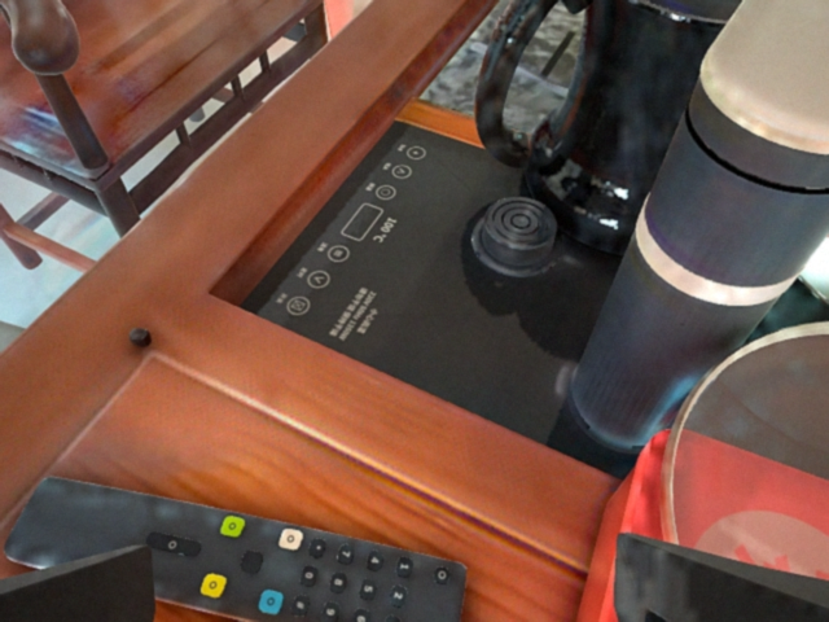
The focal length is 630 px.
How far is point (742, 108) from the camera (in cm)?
16.6
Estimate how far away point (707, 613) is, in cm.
7.8
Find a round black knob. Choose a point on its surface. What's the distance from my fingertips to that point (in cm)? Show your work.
Where the fingertips would meet: at (382, 574), depth ≈ 11.3 cm
Round black knob: at (525, 244), depth ≈ 36.7 cm
Forward = object depth - fingertip depth = 36.7 - 11.3 = 25.4 cm
Right of the fingertips ≈ 7.1 cm
Down from the fingertips ≈ -8.7 cm
Total distance = √(forward² + right² + down²) = √(25.4² + 7.1² + (-8.7)²) = 27.8 cm
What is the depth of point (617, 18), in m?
0.30
